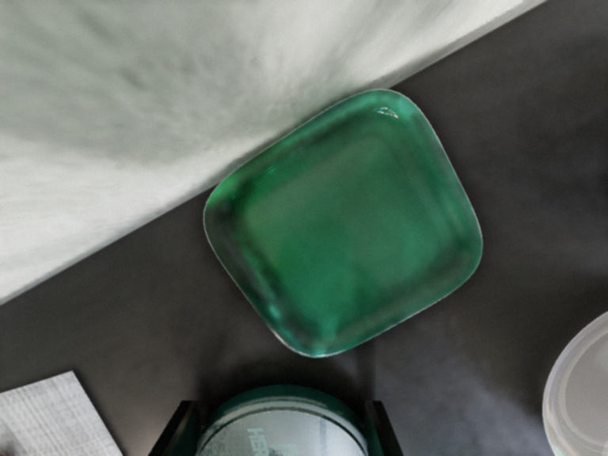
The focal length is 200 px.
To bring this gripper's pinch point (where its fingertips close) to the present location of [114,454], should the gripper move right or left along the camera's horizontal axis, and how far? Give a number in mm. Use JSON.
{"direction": "left", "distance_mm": 83}

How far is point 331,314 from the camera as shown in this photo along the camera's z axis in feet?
0.278

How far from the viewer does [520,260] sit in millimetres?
85

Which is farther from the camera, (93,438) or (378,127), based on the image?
(93,438)

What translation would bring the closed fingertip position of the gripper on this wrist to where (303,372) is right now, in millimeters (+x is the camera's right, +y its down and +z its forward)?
(10, -18, -8)

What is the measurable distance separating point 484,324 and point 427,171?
0.074m

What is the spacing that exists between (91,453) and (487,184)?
8.61 inches

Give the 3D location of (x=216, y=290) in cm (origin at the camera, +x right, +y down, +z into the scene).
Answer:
(-3.8, 2.7, 8.6)

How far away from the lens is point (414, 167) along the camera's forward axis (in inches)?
2.94

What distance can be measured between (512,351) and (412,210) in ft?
0.277

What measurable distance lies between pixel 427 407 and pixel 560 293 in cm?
7.9

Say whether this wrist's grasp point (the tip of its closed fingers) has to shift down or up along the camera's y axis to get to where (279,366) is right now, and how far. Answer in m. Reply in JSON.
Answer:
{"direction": "up", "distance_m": 0.021}

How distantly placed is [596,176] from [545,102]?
0.037 meters

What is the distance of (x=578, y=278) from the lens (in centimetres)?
8.6

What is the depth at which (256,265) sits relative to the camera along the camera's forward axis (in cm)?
8.0

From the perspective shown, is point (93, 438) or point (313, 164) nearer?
point (313, 164)

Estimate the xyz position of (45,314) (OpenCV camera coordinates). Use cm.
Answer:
(-11.3, 3.8, 8.7)

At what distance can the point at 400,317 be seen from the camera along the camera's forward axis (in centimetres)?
8.1

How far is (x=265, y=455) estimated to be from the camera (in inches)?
3.48

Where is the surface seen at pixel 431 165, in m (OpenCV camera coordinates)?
(0.046, -0.022, 0.072)

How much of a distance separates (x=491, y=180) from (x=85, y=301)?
17.6 cm

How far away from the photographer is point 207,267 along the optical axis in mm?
84

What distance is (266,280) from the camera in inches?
3.20

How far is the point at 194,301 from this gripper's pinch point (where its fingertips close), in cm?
6.7

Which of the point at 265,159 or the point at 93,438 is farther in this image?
the point at 93,438
